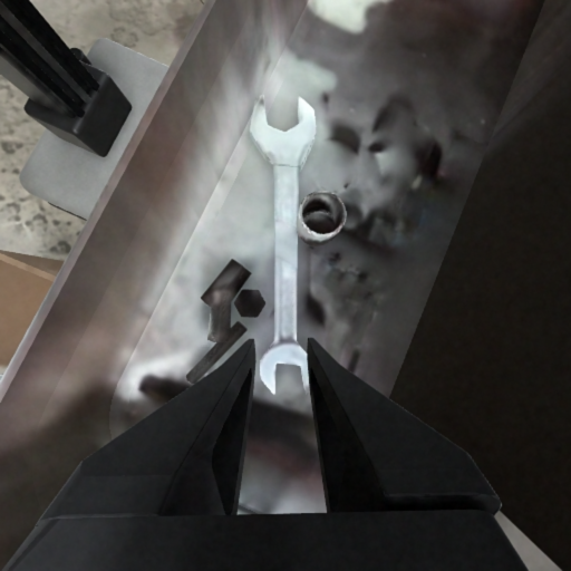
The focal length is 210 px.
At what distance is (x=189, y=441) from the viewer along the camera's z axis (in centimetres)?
4.3

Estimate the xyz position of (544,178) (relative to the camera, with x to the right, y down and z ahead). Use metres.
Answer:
(0.115, -0.047, 0.095)

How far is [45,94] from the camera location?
40.6 centimetres

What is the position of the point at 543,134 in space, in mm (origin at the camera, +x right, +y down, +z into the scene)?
(126, -74, 105)

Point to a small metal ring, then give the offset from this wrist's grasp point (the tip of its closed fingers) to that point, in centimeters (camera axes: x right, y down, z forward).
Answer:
(318,226), offset (2.3, -6.9, 2.1)

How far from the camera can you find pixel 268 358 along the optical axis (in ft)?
0.41

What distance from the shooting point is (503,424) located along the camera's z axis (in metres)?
0.07

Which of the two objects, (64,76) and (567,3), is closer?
(567,3)

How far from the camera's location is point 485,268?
0.10 meters

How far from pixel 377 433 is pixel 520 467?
59 millimetres

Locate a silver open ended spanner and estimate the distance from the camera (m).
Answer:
[282, 161], 0.133 m

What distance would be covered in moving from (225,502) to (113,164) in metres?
0.73

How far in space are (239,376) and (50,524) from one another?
49 mm

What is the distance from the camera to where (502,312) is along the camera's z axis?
88 millimetres

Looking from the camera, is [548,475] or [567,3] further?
[567,3]

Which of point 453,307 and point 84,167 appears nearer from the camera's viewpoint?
point 453,307

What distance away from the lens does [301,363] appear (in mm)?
126

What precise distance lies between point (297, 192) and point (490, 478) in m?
0.15

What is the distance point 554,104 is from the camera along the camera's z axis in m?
0.11
